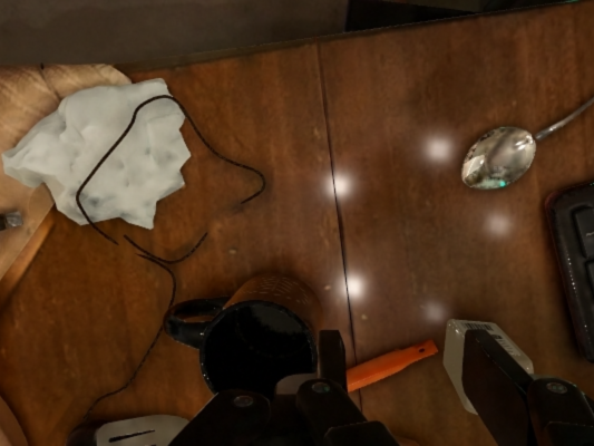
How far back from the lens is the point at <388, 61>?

Close to 39.9 cm.

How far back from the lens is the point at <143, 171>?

Close to 41.5 cm.

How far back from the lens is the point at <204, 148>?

Close to 42.2 cm.

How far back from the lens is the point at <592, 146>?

Close to 39.2 cm.

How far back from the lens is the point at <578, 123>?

Close to 39.1 cm.

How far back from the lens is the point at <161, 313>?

Close to 44.2 cm.

